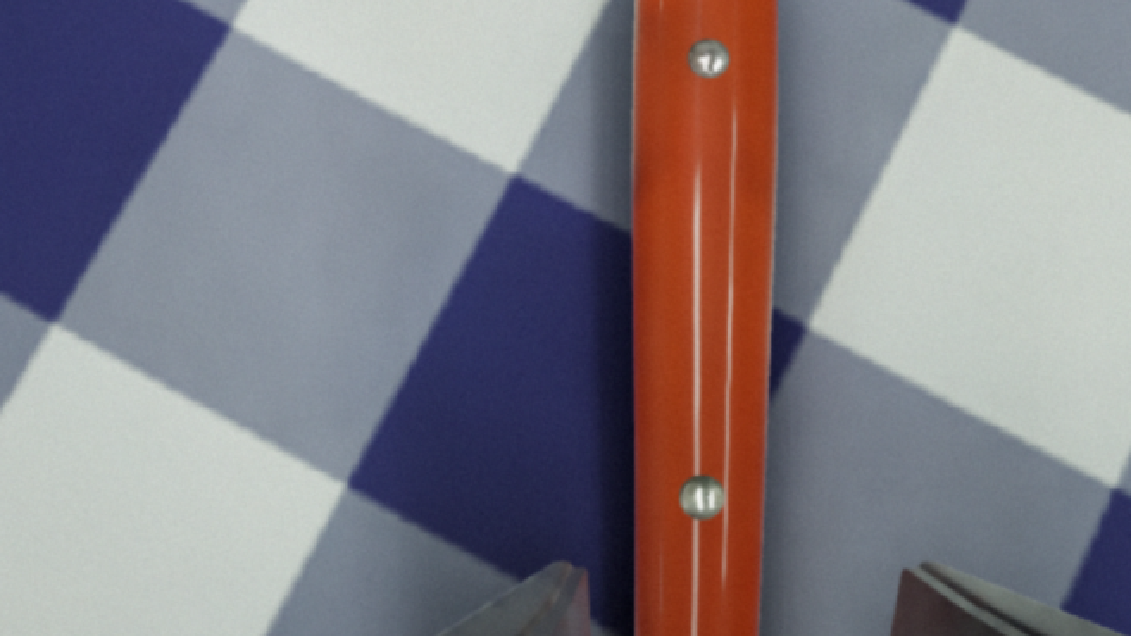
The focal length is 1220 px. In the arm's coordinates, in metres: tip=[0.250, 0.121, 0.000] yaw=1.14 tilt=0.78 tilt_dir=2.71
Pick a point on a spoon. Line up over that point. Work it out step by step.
Spoon: pixel (726, 68)
Spot straight below the gripper: (719, 562)
Offset right in the picture ≈ 0.001 m
Offset up in the picture ≈ 0.055 m
Picture right, in the arm's axes = (cos(yaw), sin(yaw)) = (cos(1.14), sin(1.14)) = (0.418, 0.909)
Picture up, in the arm's axes = (-sin(yaw), cos(yaw)) = (-0.909, 0.418)
Move = offset right · picture right + offset up · picture up = 0.001 · (0.418, 0.909) + 0.055 · (-0.909, 0.418) = (-0.050, 0.024) m
Target = tip + move = (0.250, 0.121) + (-0.050, 0.024) = (0.200, 0.145) m
Length of the move = √((-0.050)² + 0.024²) = 0.055 m
Lined up already (within 0.02 m)? 0.055 ≥ 0.02, so no
